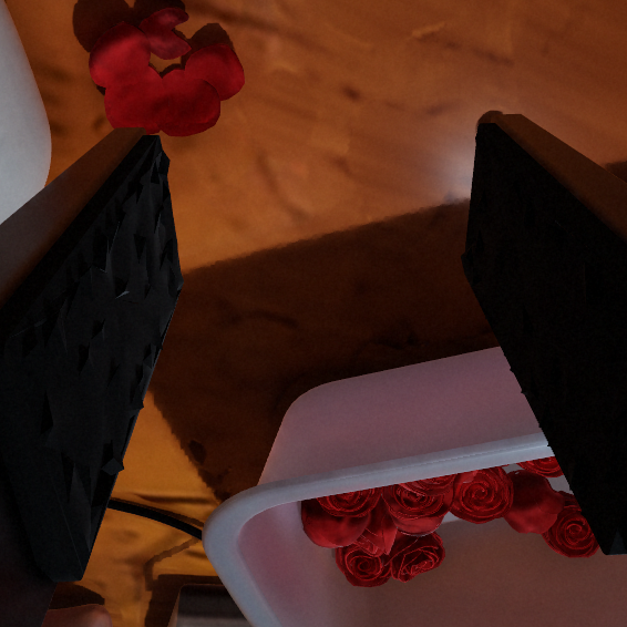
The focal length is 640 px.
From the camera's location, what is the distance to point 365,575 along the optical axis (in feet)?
1.135

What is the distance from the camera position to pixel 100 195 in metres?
0.063

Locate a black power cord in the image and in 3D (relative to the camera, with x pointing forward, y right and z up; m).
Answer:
(125, 505), at (0.332, -0.096, -0.098)

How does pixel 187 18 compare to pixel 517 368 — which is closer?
pixel 517 368

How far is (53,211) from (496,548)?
35.2 cm

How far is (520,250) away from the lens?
0.222 feet

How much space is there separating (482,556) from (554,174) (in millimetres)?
335

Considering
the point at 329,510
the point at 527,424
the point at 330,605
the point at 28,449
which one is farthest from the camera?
the point at 330,605

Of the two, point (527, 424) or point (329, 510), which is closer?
point (527, 424)

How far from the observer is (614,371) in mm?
48

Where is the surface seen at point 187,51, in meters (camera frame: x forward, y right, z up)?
(0.181, -0.035, 0.073)

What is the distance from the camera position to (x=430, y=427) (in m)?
0.233

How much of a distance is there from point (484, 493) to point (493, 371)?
0.286 feet

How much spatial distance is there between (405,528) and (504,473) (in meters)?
0.057

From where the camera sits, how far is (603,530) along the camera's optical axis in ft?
0.166

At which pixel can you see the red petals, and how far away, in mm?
(180,111), 190 mm

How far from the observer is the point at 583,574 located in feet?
1.125

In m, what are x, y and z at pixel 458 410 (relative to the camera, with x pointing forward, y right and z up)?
(0.237, 0.053, -0.036)

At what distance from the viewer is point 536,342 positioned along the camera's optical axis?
0.063 meters
